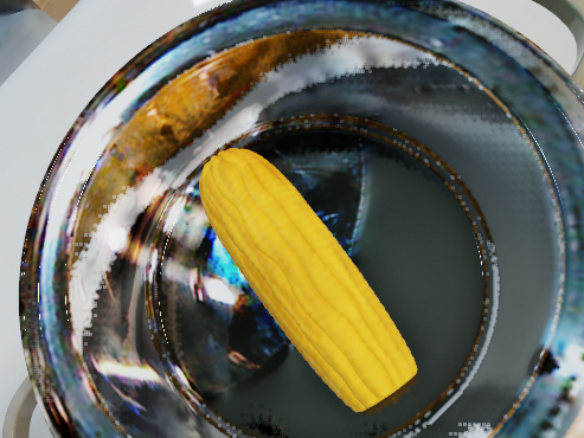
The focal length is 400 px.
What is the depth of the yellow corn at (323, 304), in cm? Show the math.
Real span ≈ 15.0 cm
Edges: (214, 156), (389, 394)
Span in pixels = sqrt((389 - 214)^2 + (394 - 156)^2) = 295 px
Distance from the camera = focal length * real span / span in pixels = 400 * 15.0 / 295 = 20.3 cm
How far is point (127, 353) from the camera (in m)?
0.21
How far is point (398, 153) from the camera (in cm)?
25.0
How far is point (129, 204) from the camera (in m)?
0.24
